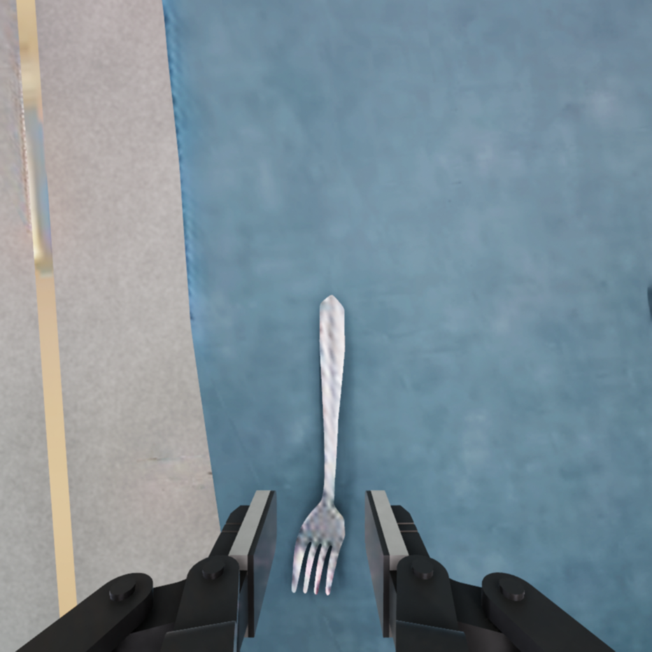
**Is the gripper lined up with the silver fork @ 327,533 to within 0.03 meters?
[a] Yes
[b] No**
[b] No

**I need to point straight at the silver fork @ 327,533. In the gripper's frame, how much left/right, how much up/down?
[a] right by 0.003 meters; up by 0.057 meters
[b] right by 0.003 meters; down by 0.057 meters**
[b] right by 0.003 meters; down by 0.057 meters

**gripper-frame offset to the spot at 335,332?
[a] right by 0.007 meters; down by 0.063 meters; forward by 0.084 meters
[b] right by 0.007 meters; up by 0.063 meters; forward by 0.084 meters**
[b] right by 0.007 meters; up by 0.063 meters; forward by 0.084 meters

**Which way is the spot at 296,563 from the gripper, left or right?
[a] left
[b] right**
[a] left

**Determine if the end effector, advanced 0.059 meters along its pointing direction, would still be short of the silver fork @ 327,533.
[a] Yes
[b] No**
[a] Yes

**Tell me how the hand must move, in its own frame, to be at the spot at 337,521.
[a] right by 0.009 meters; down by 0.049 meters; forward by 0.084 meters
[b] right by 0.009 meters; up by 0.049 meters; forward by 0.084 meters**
[a] right by 0.009 meters; down by 0.049 meters; forward by 0.084 meters

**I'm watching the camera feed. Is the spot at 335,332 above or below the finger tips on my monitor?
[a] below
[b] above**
[b] above

